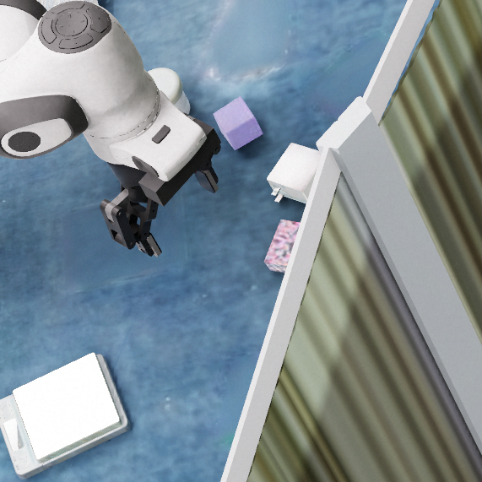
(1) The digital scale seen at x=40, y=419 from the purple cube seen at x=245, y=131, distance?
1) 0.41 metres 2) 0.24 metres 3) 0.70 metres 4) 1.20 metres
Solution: 1) 0.41 metres
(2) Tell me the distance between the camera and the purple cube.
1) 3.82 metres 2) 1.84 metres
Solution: 1) 3.82 metres
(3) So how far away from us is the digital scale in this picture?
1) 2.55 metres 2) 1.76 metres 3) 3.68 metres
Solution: 3) 3.68 metres
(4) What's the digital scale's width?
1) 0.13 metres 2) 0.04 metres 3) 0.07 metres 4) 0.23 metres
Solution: 1) 0.13 metres
